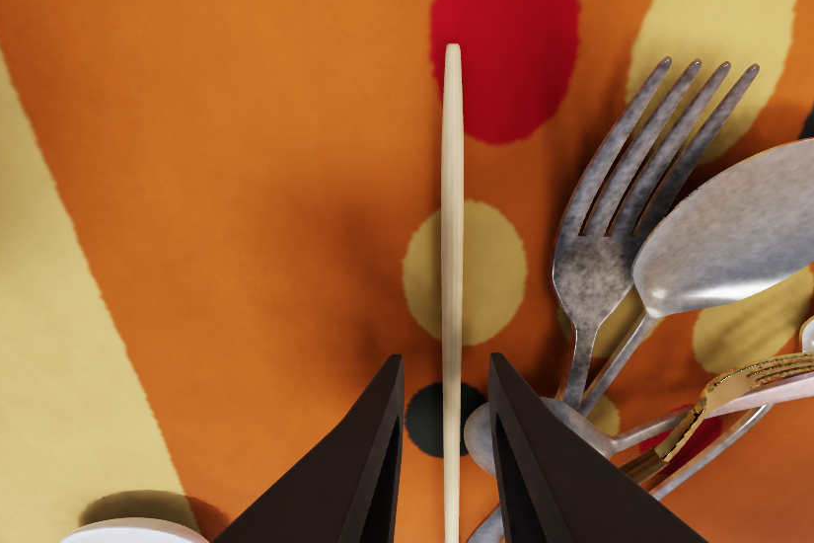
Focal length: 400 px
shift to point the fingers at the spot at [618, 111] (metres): right: 0.038, up: 0.066
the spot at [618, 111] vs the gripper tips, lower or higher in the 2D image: higher
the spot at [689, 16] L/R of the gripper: right
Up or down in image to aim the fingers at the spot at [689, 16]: up
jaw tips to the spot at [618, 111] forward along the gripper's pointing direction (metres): 0.009
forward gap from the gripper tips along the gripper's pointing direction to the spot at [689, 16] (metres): 0.010
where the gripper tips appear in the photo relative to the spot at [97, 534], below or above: above
